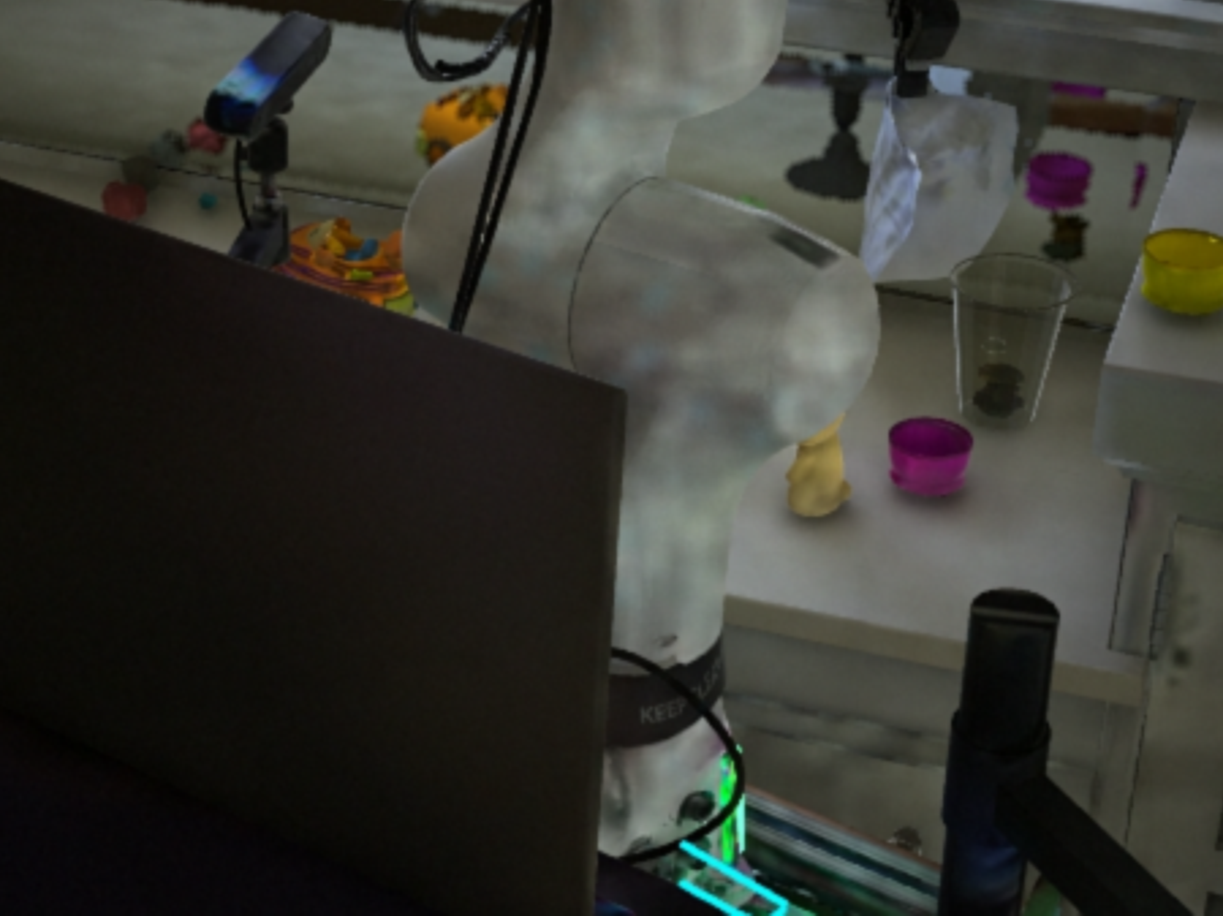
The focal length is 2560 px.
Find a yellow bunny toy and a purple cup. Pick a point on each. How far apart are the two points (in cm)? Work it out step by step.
Yellow bunny toy: pixel (819, 485), depth ≈ 173.4 cm
Purple cup: pixel (922, 458), depth ≈ 175.0 cm
Offset across the image ≈ 7.4 cm
Depth offset = 175.0 − 173.4 = 1.6 cm
Distance = √(offset across the image² + depth offset²) = √(7.4² + 1.6²) = 7.6 cm
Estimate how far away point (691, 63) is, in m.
1.17
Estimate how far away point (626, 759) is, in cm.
130.7
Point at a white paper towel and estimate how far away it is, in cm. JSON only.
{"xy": [960, 180], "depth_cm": 189.0}
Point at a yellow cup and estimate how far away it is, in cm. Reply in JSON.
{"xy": [1194, 286], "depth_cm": 153.4}
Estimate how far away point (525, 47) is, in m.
1.12
